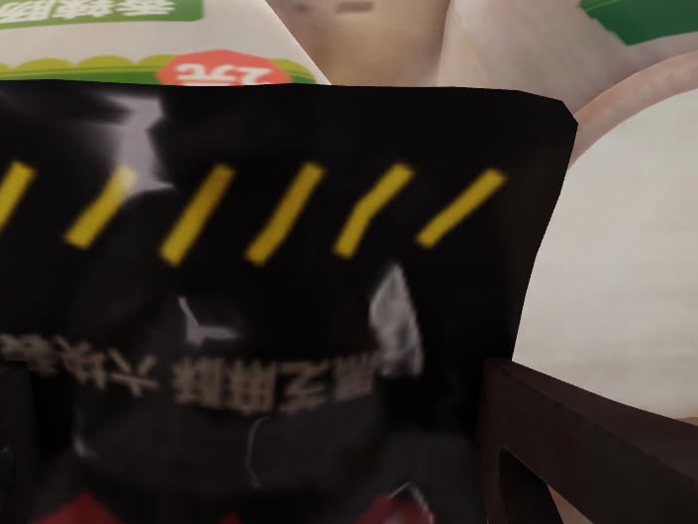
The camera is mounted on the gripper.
> Am I right that point 537,42 is closer to the camera than point 296,168, or not?
no
> 20 cm: is point 372,161 farther than that from the camera?
no
> How far away from the viewer does point 386,240 sit?
11 cm
> Point 286,191 — depth?
10 cm
> how far away is point 537,42 from point 280,394
10 cm
> distance from camera to point 280,394?
11 cm
> If I'm looking through this camera, how far away is point 672,107?
27 cm
> Straight-line distance, point 672,107 to point 286,191?
20 cm
